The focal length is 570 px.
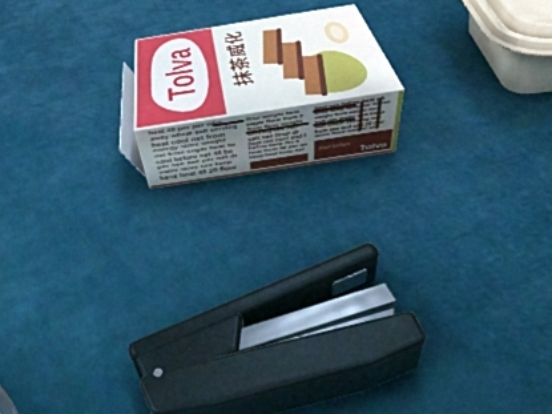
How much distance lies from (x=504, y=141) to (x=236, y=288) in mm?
185

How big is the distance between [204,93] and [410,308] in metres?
0.161

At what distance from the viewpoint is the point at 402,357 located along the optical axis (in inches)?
9.25

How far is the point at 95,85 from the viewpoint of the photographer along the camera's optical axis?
41.8 cm

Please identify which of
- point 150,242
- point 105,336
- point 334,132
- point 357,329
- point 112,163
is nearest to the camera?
point 357,329

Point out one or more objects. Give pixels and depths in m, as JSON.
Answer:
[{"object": "black stapler", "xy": [234, 346], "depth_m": 0.232}]

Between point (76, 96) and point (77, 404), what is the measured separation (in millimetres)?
246

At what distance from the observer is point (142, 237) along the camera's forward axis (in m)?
0.310

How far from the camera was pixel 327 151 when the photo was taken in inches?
13.32

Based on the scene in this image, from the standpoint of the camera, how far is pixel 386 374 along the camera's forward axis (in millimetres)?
240

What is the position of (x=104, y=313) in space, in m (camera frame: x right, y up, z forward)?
(-0.086, -0.053, 0.276)

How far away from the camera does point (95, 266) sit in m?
0.297

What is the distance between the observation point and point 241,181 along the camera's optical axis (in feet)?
1.107

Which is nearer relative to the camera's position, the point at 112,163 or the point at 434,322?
the point at 434,322

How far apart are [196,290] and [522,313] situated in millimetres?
151

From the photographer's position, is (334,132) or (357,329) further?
(334,132)

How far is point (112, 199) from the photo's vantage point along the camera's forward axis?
0.332 meters

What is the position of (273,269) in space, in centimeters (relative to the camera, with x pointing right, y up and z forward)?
(-0.2, -3.2, 29.2)
